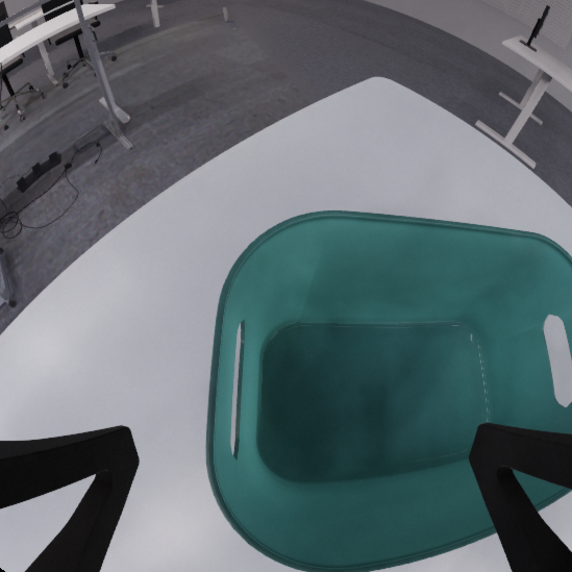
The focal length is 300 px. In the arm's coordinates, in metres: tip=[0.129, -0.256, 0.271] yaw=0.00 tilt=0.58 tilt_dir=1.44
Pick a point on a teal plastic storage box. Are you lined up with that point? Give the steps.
Teal plastic storage box: at (369, 390)
Spot straight below the gripper: (282, 429)
Gap right in the picture ≈ 0.076 m
Gap up in the picture ≈ 0.034 m
Picture right, in the arm's axes = (cos(yaw), sin(yaw)) = (cos(0.00), sin(0.00)) = (1.000, 0.000)
Picture up, in the arm's axes = (-sin(yaw), cos(yaw)) = (0.000, 1.000)
Move = gap right × picture right + gap up × picture up = 0.076 × (1.000, 0.000) + 0.034 × (0.000, 1.000) = (0.076, 0.034) m
New position = tip + move = (0.129, -0.256) + (0.076, 0.034) = (0.205, -0.222) m
Distance to move = √(0.076² + 0.034²) = 0.083 m
Lined up (within 0.02 m)? 0.083 ≥ 0.02, so no
